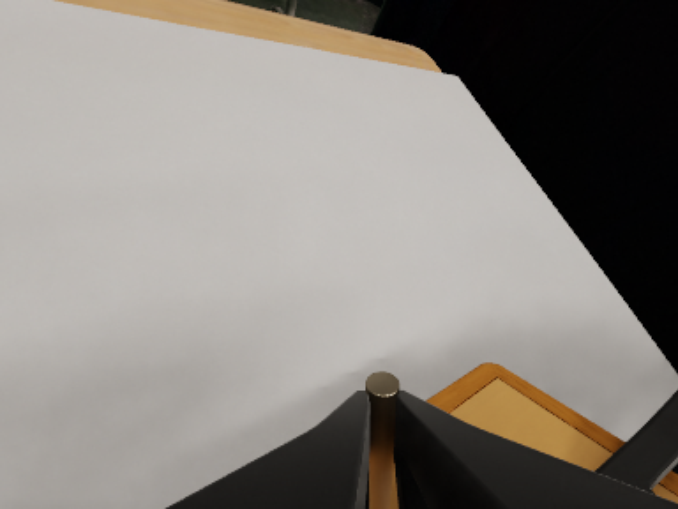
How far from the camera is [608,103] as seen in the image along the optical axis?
3.240 feet

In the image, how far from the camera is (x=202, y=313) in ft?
0.517

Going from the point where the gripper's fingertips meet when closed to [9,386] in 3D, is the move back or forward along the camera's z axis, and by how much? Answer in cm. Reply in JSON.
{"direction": "forward", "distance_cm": 5.1}

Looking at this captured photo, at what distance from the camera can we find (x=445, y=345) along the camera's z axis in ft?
0.656

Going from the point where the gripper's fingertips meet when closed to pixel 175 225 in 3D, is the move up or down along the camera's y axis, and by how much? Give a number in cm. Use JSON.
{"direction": "up", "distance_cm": 5.6}

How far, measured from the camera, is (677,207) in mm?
895

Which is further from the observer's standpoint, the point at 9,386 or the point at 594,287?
the point at 594,287

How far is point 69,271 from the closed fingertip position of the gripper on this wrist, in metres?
0.157

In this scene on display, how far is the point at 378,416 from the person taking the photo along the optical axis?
64mm

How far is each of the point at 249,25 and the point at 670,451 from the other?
44.4 centimetres

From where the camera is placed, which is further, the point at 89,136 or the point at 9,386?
the point at 89,136

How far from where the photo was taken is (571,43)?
43.34 inches

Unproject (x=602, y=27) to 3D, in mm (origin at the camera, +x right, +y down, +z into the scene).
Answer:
(954, -813, 973)

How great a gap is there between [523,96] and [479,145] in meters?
1.285

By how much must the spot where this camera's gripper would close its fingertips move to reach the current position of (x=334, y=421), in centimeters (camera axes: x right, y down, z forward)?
(-1.1, -1.6, -2.9)

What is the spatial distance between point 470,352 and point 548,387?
0.076 metres

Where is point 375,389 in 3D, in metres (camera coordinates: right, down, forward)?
(0.008, 0.030, 0.064)

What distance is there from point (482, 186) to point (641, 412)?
0.254 meters

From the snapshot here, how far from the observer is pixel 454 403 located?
11.3 centimetres

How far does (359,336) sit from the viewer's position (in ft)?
0.594

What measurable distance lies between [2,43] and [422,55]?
1.591 ft

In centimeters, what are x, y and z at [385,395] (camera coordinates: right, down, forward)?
(1.1, 3.0, 6.2)

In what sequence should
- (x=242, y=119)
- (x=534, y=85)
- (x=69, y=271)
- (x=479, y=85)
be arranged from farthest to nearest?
(x=479, y=85) → (x=534, y=85) → (x=242, y=119) → (x=69, y=271)

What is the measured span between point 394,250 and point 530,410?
137 millimetres

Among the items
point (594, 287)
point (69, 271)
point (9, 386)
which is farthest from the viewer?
point (594, 287)

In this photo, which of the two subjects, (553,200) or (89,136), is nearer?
(89,136)

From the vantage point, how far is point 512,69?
1.243 m
